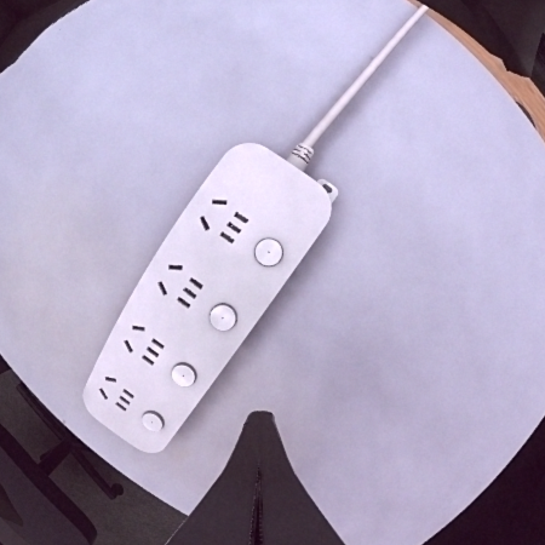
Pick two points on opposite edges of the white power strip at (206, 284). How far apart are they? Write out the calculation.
Actual size ≈ 6.6 cm
Opposite edges: (157, 250), (257, 321)
Size in the image = sqrt((257 - 157)^2 + (321 - 250)^2) = 123 px
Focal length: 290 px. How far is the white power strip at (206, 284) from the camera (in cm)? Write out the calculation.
Distance from the camera = focal length * actual size / size in the image = 290 * 6.6 / 123 = 15.6 cm
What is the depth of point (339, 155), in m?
0.17
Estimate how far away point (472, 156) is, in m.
0.17
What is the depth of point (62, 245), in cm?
17.9
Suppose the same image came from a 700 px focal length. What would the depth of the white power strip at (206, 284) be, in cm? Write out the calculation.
Distance from the camera = focal length * actual size / size in the image = 700 * 6.6 / 123 = 37.6 cm
